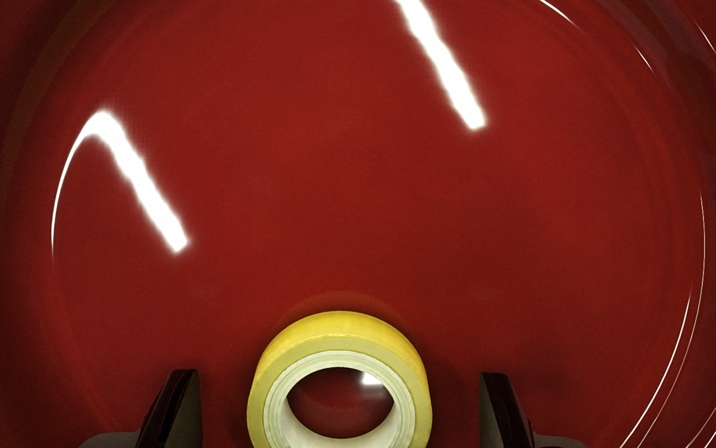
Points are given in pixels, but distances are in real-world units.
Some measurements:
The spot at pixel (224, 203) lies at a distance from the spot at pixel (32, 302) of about 5.6 centimetres.
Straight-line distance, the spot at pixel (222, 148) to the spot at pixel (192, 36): 2.7 centimetres.
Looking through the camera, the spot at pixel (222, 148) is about 19.0 centimetres away.
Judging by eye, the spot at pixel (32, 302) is 20.1 centimetres from the camera.
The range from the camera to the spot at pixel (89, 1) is 17.5 centimetres.
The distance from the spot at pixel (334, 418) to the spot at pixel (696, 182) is 10.8 centimetres.
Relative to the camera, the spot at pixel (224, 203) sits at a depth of 19.3 centimetres.
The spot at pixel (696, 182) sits 19.1 centimetres from the camera.
